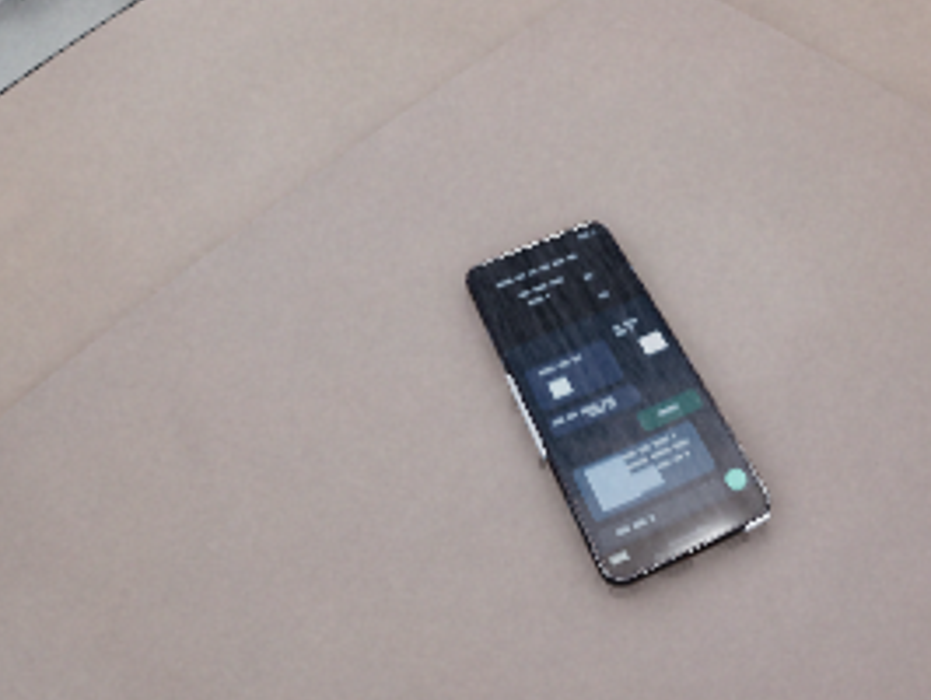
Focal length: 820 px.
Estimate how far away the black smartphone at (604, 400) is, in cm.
36.8
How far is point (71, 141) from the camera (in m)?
0.552
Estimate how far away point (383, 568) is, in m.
0.326
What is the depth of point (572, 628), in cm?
29.9
